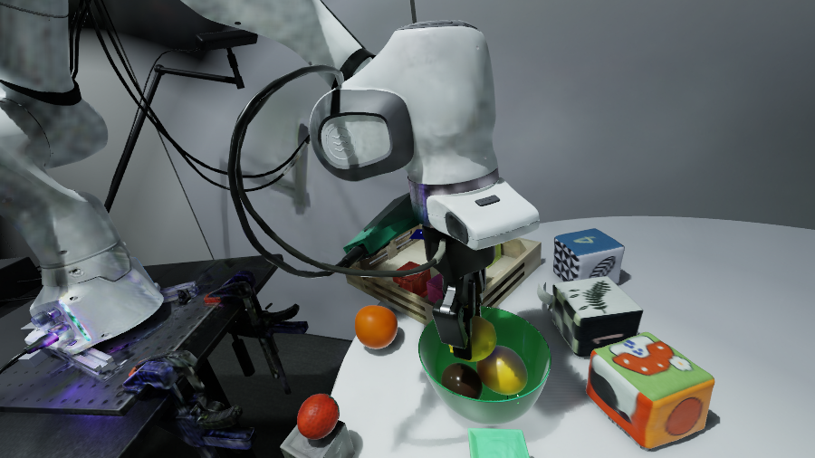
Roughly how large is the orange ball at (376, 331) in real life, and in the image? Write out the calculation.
True size ≈ 6.7 cm
Opposite edges: (376, 305), (376, 349)
Size in the image = 349 - 305 = 44 px
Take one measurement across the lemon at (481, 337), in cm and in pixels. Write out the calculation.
True size ≈ 5.1 cm
Opposite edges: (475, 361), (487, 320)
Size in the image = √((487 - 475)² + (361 - 320)²) = 43 px
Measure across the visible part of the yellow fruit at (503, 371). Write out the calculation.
True size ≈ 5.5 cm
Opposite edges: (486, 386), (520, 358)
Size in the image = √((520 - 486)² + (386 - 358)²) = 44 px
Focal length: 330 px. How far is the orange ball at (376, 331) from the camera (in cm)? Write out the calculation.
Depth = focal length · true size / size in the image = 330 · 6.7 / 44 = 50.2 cm
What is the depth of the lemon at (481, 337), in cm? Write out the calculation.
Depth = focal length · true size / size in the image = 330 · 5.1 / 43 = 39.1 cm
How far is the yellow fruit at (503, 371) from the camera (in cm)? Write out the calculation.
Depth = focal length · true size / size in the image = 330 · 5.5 / 44 = 41.2 cm
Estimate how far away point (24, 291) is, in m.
0.911
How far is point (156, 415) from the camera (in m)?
0.444
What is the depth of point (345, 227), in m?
1.338
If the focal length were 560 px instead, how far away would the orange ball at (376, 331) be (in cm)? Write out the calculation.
Depth = focal length · true size / size in the image = 560 · 6.7 / 44 = 85.3 cm
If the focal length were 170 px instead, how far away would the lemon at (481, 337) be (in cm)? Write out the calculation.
Depth = focal length · true size / size in the image = 170 · 5.1 / 43 = 20.2 cm
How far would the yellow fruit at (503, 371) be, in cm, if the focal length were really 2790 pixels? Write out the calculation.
Depth = focal length · true size / size in the image = 2790 · 5.5 / 44 = 348.8 cm
